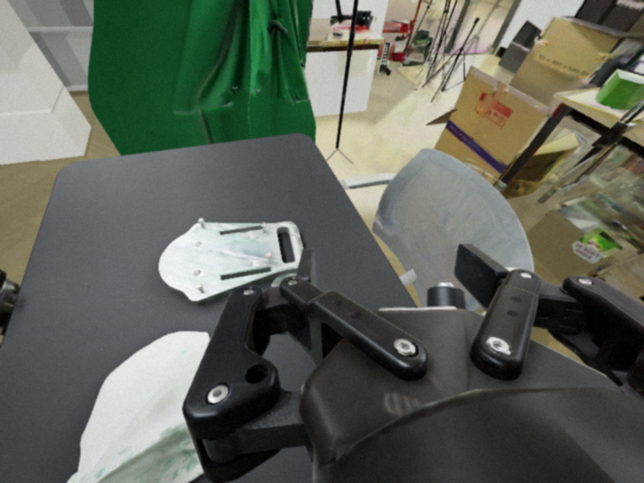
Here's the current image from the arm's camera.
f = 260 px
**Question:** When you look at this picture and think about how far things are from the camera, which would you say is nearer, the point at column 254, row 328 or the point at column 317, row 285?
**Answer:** the point at column 254, row 328

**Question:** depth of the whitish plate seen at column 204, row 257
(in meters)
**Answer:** 0.510 m

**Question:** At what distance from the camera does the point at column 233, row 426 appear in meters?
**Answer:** 0.063 m

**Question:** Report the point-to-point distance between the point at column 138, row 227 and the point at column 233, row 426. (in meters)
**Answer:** 0.641 m

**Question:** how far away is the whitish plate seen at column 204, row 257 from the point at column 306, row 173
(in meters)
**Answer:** 0.370 m

